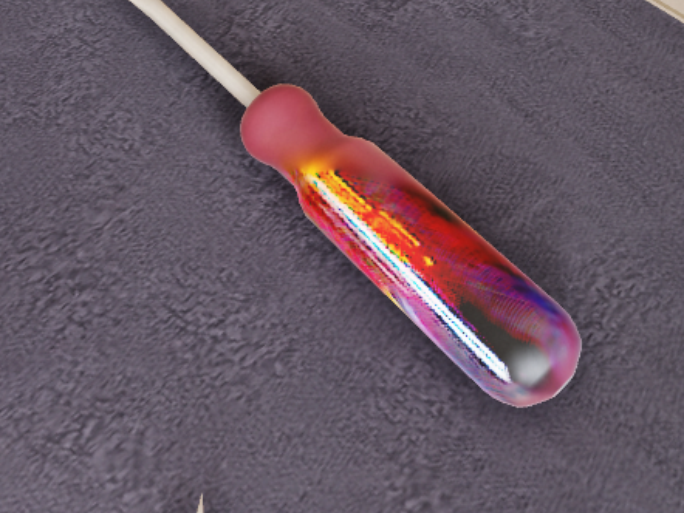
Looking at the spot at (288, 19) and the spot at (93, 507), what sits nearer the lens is the spot at (93, 507).
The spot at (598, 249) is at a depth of 0.226 m.
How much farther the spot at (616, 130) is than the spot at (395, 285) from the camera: 0.045 m.
